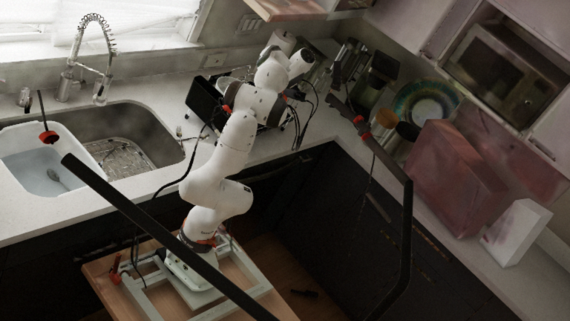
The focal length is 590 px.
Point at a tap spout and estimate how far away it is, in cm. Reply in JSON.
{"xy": [99, 101], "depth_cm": 212.7}
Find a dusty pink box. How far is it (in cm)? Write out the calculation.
Location: (472, 197)
Opposite edges: (417, 139), (488, 219)
Apparent span = √((488 − 417)² + (219 − 139)²) = 107 px
True span ≈ 51.8 cm
Depth = focal length × true span ÷ apparent span = 590 × 51.8 ÷ 107 = 285.6 cm
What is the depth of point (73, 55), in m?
2.196
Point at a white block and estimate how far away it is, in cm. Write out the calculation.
Location: (528, 215)
Opposite edges: (494, 257), (535, 202)
Apparent span = √((535 − 494)² + (257 − 202)²) = 69 px
True span ≈ 33.0 cm
Depth = focal length × true span ÷ apparent span = 590 × 33.0 ÷ 69 = 282.2 cm
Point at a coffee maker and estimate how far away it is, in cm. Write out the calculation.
Location: (372, 84)
Opposite edges: (358, 76), (383, 92)
Apparent span = √((383 − 358)² + (92 − 76)²) = 30 px
True span ≈ 16.6 cm
Depth = focal length × true span ÷ apparent span = 590 × 16.6 ÷ 30 = 326.5 cm
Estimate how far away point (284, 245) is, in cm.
363.2
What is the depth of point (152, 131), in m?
2.571
